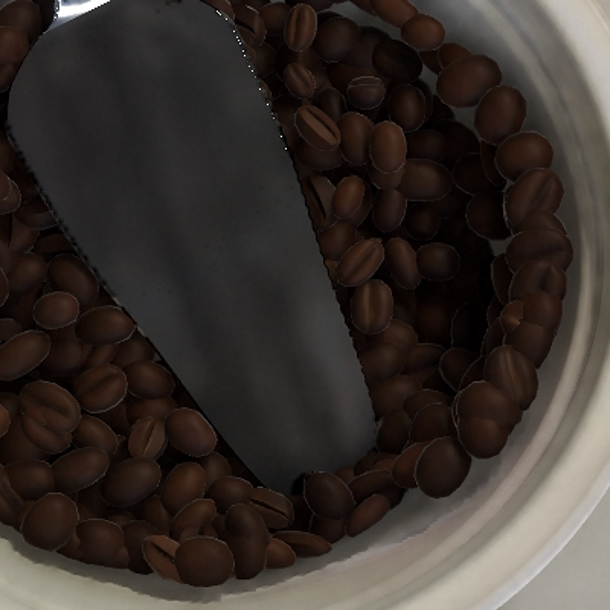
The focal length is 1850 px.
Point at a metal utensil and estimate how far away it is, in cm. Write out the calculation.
Location: (157, 144)
Edge pixels: (105, 288), (300, 181)
Size in pixels = √((300 − 105)² + (288 − 181)²) = 222 px
Real size ≈ 4.0 cm
Depth = focal length × real size / size in pixels = 1850 × 4.0 / 222 = 33.3 cm
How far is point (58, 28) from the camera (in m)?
0.328
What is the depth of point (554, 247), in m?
0.309
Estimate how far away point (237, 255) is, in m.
0.328
